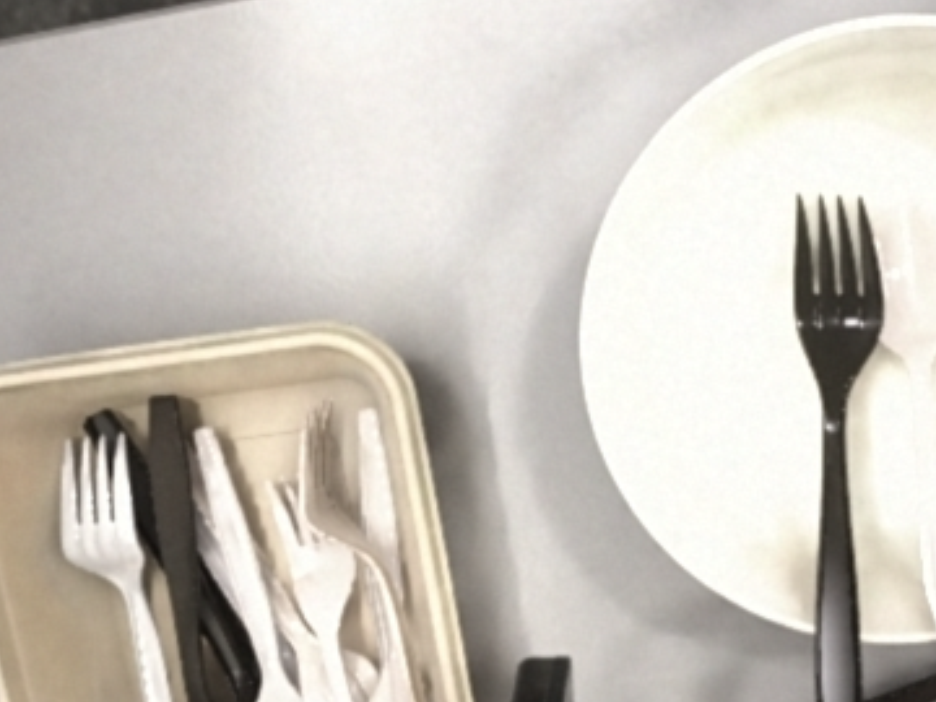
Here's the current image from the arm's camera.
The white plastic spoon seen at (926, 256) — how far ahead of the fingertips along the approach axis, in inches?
Ignoring sideways offset, the white plastic spoon is ahead of the fingertips along the tool axis by 8.4 in.
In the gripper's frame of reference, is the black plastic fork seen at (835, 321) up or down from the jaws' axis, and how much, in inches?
For the arm to point straight at the black plastic fork seen at (835, 321), its up/down shift in the gripper's own frame is 1.1 in up.
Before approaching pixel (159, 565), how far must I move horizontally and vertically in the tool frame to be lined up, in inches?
To line the gripper up with pixel (159, 565) in its own frame, it should move 7.9 in left and 2.5 in down.
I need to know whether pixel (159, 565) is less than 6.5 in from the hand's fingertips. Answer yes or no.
No.
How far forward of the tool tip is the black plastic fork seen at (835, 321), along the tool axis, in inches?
Along where the gripper points, the separation between its tips and the black plastic fork seen at (835, 321) is 7.1 in.
